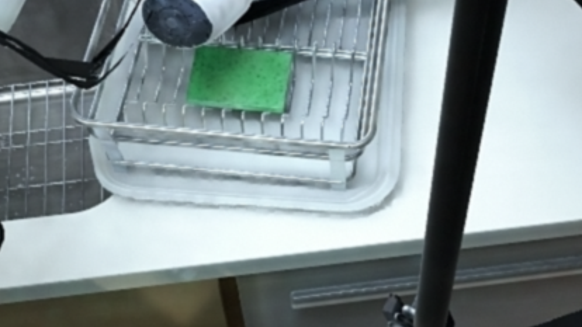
the green sponge located at (220, 77) depth (from camera) (m) ... 1.21
the metal dish rack located at (335, 162) range from camera (m) ... 1.11
farther from viewpoint the surface at (89, 104) vs the surface at (243, 277) ... surface at (89, 104)
Euclidean the metal dish rack located at (335, 162)–the green sponge located at (220, 77) (m) ... 0.20
measured depth of the surface at (394, 3) (m) ... 1.32
the surface at (214, 312) or the surface at (68, 25) nearer camera ... surface at (214, 312)
the surface at (359, 127) camera range (m) ... 1.20
